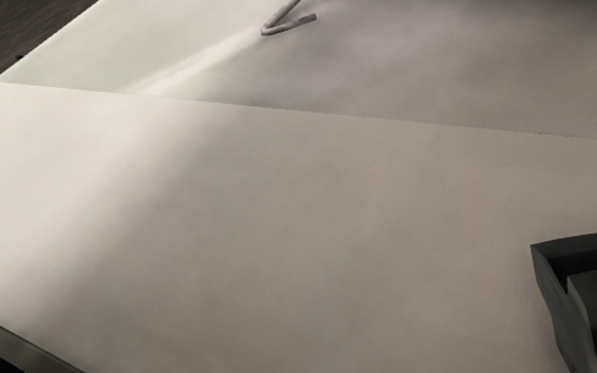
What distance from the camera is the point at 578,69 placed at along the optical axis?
26.9 centimetres

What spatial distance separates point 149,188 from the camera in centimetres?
32.2

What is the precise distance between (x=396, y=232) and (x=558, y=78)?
0.11 meters

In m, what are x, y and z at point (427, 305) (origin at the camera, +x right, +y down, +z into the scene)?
(0.044, 0.041, 0.208)

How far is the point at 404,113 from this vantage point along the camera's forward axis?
291mm

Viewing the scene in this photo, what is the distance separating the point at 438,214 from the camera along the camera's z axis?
236 mm

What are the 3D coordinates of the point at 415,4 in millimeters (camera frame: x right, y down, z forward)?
(72, -112, 367)

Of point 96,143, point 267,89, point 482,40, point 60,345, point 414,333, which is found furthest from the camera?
point 96,143

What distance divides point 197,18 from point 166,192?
0.21 m

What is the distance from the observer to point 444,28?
33.5cm

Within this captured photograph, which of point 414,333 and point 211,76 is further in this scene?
point 211,76

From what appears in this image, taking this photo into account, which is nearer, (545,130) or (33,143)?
(545,130)

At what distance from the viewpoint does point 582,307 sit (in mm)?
132

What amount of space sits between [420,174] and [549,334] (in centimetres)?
9.2

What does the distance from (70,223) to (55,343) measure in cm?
8.0

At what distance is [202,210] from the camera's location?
292 millimetres

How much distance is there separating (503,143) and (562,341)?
104 millimetres

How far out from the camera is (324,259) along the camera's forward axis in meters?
0.24

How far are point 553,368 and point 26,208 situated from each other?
29.1 cm

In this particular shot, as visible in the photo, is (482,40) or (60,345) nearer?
(60,345)

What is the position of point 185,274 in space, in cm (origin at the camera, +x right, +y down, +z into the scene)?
(-4.8, 3.8, 26.4)

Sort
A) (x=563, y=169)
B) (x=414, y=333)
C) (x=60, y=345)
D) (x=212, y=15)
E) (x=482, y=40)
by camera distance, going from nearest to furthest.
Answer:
(x=414, y=333) → (x=563, y=169) → (x=60, y=345) → (x=482, y=40) → (x=212, y=15)

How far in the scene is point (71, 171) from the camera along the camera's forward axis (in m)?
0.36
